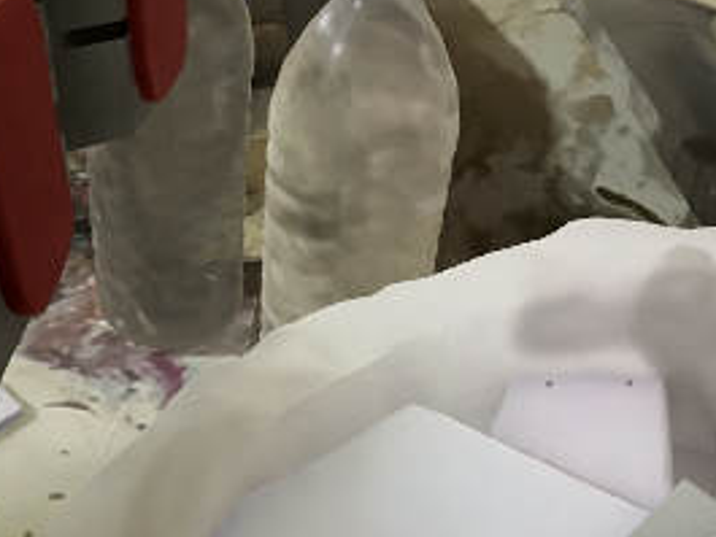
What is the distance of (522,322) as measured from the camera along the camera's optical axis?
26.5 centimetres

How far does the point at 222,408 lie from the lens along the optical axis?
0.23 metres

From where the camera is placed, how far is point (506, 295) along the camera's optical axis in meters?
0.27

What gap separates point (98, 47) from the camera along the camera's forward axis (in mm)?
111

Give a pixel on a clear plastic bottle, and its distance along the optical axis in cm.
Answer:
[352,138], 27.9 cm

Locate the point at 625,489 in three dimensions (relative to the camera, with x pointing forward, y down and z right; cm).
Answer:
(21.5, 6.5, 7.4)

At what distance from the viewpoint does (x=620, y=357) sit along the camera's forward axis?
26.2cm

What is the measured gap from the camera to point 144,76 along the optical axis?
11.8 centimetres

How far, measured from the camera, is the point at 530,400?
0.862 ft

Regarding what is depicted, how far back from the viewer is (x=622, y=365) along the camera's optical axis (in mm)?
263

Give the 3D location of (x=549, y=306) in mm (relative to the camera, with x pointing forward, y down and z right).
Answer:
(261, 13, 63)
